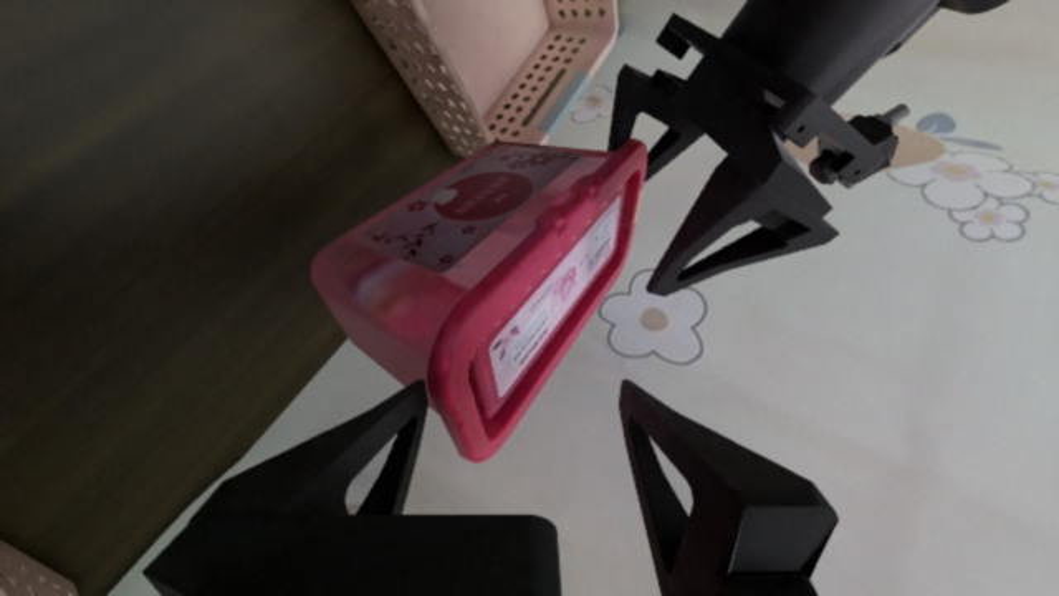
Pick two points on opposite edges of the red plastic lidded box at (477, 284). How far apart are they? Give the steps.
Physical span ≈ 16.8 cm
Edges: (387, 371), (630, 139)
Span in pixels = √((630 - 387)² + (371 - 139)²) = 336 px
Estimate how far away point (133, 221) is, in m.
0.207
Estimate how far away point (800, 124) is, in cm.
12.2
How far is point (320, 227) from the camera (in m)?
0.294
